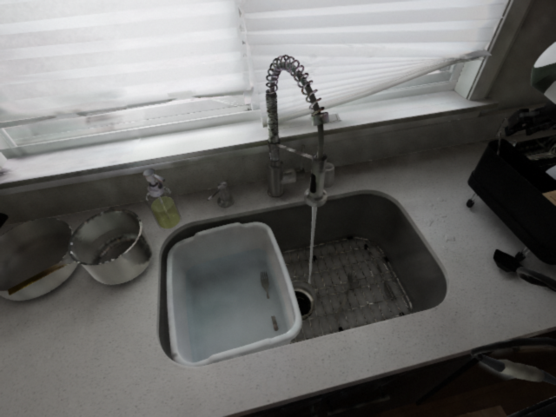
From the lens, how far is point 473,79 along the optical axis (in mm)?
950

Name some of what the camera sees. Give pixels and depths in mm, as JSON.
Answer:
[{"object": "black rectangular container", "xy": [510, 188], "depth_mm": 751}, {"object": "metal sink grid", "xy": [350, 237], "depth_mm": 1113}, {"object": "metal pot", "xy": [117, 254], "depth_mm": 841}, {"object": "tap spout", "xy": [313, 195], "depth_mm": 698}, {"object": "black dish rack", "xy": [512, 225], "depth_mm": 768}]

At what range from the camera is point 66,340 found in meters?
0.693

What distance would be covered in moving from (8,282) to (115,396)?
450mm

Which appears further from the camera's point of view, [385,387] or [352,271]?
[352,271]

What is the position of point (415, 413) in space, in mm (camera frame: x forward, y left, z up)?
(1333, -590, -881)

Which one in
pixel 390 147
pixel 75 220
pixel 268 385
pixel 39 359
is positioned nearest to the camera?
pixel 268 385

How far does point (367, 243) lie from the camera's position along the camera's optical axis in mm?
1113

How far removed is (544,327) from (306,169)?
717 millimetres

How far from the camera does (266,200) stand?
3.154ft

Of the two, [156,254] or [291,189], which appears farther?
[291,189]

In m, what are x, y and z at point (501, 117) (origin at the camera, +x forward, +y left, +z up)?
(1.064, -0.766, 0.311)

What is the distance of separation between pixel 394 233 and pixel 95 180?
919 mm

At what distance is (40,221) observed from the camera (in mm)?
853

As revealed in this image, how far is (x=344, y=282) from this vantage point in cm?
100.2

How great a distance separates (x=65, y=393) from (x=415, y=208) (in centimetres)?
95.5

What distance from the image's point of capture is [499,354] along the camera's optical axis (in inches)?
32.08

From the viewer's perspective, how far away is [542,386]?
1.384m
